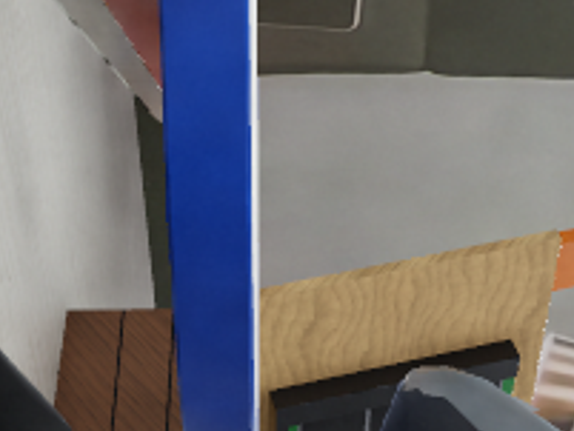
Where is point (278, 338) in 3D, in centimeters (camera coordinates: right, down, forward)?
(-0.4, 5.3, 62.1)

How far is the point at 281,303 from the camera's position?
0.607 metres

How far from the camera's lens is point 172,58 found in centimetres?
8.7

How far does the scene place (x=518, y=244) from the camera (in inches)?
24.65

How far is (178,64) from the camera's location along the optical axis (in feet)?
0.286

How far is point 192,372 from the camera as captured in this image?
10.3cm

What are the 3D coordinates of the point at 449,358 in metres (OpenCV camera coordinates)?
(0.074, 0.065, 0.658)

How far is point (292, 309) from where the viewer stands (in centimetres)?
61.1

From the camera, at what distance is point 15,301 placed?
476 millimetres

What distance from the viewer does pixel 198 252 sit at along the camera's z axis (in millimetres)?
94

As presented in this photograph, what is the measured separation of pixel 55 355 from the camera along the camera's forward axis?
567 millimetres
